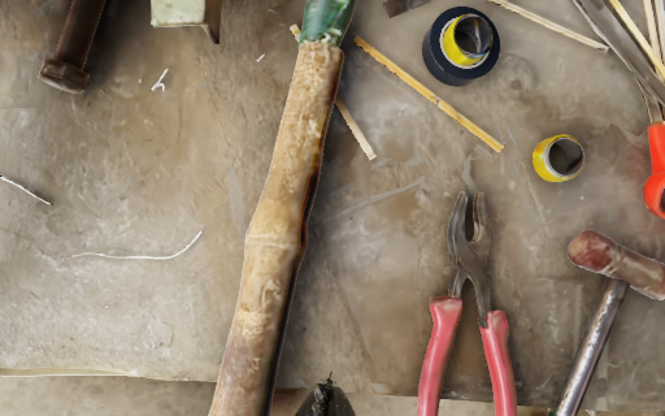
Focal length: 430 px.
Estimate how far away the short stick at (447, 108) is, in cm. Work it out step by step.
Actual size ≈ 14.3 cm
Edge pixels: (354, 38), (501, 149)
Size in the image = √((501 − 354)² + (149 − 38)²) = 184 px
Distance from the camera = focal length × actual size ÷ size in the image = 430 × 14.3 ÷ 184 = 33.4 cm
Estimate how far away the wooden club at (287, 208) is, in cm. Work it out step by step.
Actual size ≈ 3.5 cm
Edge pixels: (258, 203), (310, 213)
Size in the image = √((310 − 258)² + (213 − 203)²) = 53 px
Distance from the camera = focal length × actual size ÷ size in the image = 430 × 3.5 ÷ 53 = 28.4 cm
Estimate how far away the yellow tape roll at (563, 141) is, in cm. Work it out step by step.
Actual size ≈ 3.6 cm
Edge pixels: (558, 135), (558, 181)
Size in the image = 181 − 135 = 46 px
Distance from the camera = focal length × actual size ÷ size in the image = 430 × 3.6 ÷ 46 = 33.7 cm
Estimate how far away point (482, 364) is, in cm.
33.3
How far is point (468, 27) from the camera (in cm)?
33.2
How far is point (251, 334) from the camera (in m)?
0.274
